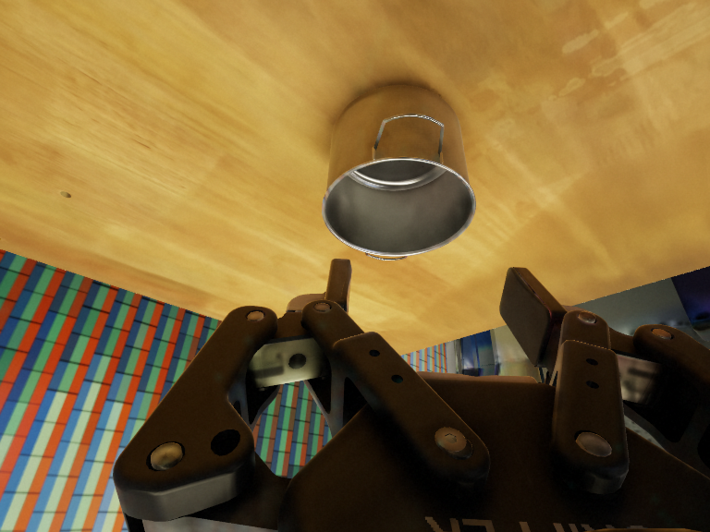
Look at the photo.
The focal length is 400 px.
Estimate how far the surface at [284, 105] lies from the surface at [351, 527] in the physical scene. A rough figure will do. 26 centimetres
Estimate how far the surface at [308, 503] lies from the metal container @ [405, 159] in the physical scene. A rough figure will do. 18 centimetres
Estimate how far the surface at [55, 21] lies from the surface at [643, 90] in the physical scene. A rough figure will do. 35 centimetres
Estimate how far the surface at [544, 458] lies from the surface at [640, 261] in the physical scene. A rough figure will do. 43 centimetres
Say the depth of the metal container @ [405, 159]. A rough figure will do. 21 centimetres
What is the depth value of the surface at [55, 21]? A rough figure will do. 23 centimetres
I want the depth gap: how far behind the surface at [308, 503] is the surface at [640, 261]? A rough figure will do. 35 centimetres
